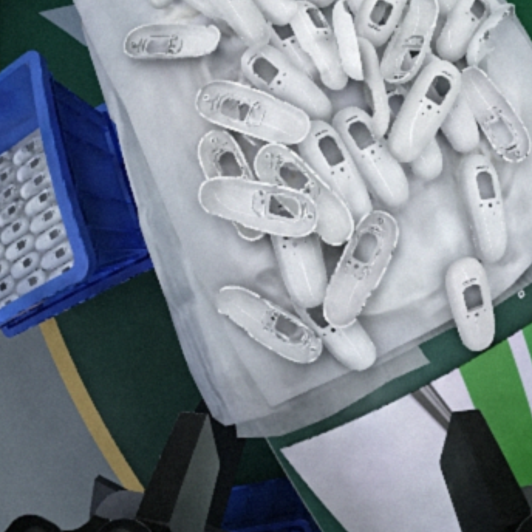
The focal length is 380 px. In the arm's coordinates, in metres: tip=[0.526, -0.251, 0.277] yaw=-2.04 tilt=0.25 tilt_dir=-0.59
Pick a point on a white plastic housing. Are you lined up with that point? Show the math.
White plastic housing: at (470, 271)
Where the gripper would land: (316, 304)
Offset right in the image ≈ 0.127 m
Offset up in the image ≈ 0.025 m
Image right, in the arm's axes = (cos(yaw), sin(yaw)) = (cos(-2.04), sin(-2.04)) = (-0.452, -0.892)
Image up, in the arm's axes = (-sin(yaw), cos(yaw)) = (0.892, -0.452)
Move = offset right × image right + offset up × image up = 0.127 × (-0.452, -0.892) + 0.025 × (0.892, -0.452) = (-0.035, -0.125) m
New position = tip + move = (0.526, -0.251) + (-0.035, -0.125) = (0.491, -0.376) m
Distance to move = √((-0.035)² + (-0.125)²) = 0.130 m
Lined up (within 0.02 m)? 0.130 ≥ 0.02, so no
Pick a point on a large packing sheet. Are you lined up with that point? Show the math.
Large packing sheet: at (204, 336)
Where the gripper would land: (316, 304)
Offset right in the image ≈ -0.100 m
Offset up in the image ≈ -0.036 m
Image right, in the arm's axes = (cos(yaw), sin(yaw)) = (cos(-2.04), sin(-2.04)) = (-0.452, -0.892)
Image up, in the arm's axes = (-sin(yaw), cos(yaw)) = (0.892, -0.452)
Move = offset right × image right + offset up × image up = -0.100 × (-0.452, -0.892) + (-0.036) × (0.892, -0.452) = (0.013, 0.105) m
New position = tip + move = (0.526, -0.251) + (0.013, 0.105) = (0.539, -0.146) m
Distance to move = √(0.013² + 0.105²) = 0.106 m
Lined up (within 0.02 m)? 0.106 ≥ 0.02, so no
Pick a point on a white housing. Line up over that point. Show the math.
White housing: at (268, 122)
Where the gripper would land: (316, 304)
Offset right in the image ≈ -0.039 m
Offset up in the image ≈ 0.148 m
Image right, in the arm's axes = (cos(yaw), sin(yaw)) = (cos(-2.04), sin(-2.04)) = (-0.452, -0.892)
Image up, in the arm's axes = (-sin(yaw), cos(yaw)) = (0.892, -0.452)
Move = offset right × image right + offset up × image up = -0.039 × (-0.452, -0.892) + 0.148 × (0.892, -0.452) = (0.150, -0.032) m
New position = tip + move = (0.526, -0.251) + (0.150, -0.032) = (0.676, -0.283) m
Distance to move = √(0.150² + (-0.032)²) = 0.153 m
Already lined up (within 0.02 m)? 0.153 ≥ 0.02, so no
